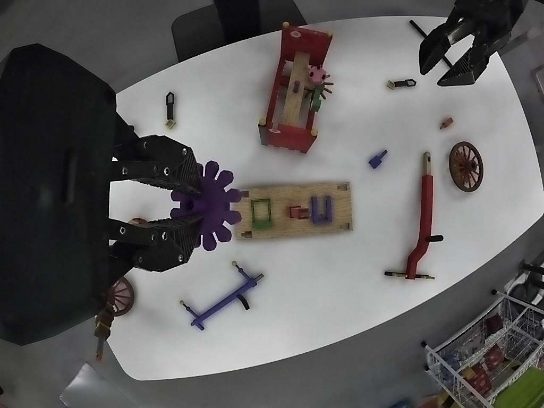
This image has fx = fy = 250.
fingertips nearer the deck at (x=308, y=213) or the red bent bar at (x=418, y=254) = the deck
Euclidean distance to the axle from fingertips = 0.270 m
